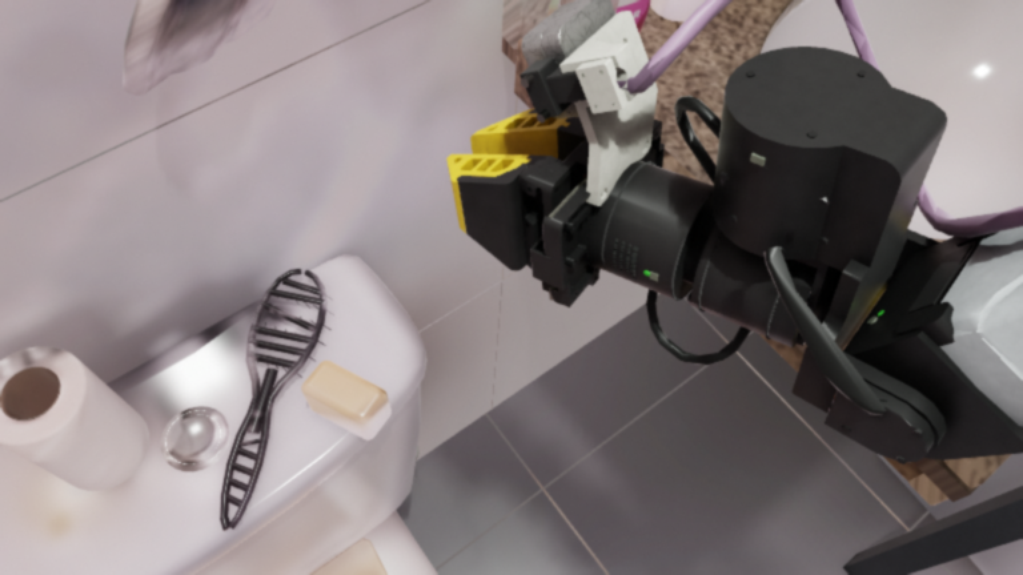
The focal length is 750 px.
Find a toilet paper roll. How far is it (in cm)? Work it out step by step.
Location: (49, 380)
Edge pixels: (40, 466), (93, 372)
Span in the image = sqrt((93 - 40)^2 + (466 - 372)^2) = 108 px
True span ≈ 7.2 cm
Depth = focal length * true span / span in the image = 750 * 7.2 / 108 = 50.0 cm
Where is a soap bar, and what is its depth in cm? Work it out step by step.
Location: (337, 389)
Edge pixels: (307, 379), (386, 420)
Span in the image = sqrt((386 - 307)^2 + (420 - 379)^2) = 89 px
True span ≈ 7.0 cm
Depth = focal length * true span / span in the image = 750 * 7.0 / 89 = 59.0 cm
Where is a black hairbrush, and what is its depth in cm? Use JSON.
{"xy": [255, 415], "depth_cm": 58.3}
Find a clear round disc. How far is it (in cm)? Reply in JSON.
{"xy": [185, 447], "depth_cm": 58.1}
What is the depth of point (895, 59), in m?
0.778
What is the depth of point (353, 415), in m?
0.554
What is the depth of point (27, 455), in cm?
48.8
